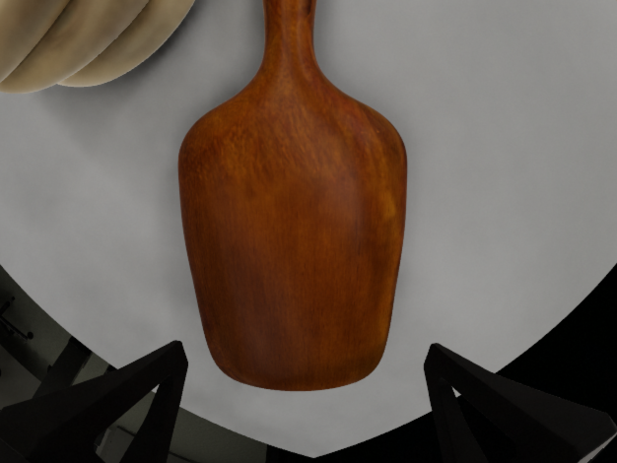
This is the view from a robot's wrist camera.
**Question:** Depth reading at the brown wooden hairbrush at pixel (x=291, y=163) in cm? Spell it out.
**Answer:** eight centimetres

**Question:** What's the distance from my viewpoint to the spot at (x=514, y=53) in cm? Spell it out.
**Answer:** nine centimetres

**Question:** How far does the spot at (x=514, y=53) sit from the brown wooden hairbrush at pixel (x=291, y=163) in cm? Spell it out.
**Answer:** twelve centimetres

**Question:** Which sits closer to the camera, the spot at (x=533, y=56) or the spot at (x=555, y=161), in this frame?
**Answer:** the spot at (x=533, y=56)

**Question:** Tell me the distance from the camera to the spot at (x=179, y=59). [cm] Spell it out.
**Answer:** ten centimetres

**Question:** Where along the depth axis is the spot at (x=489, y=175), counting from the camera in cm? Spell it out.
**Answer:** twelve centimetres

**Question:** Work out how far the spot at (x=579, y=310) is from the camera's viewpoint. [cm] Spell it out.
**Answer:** seventy-eight centimetres

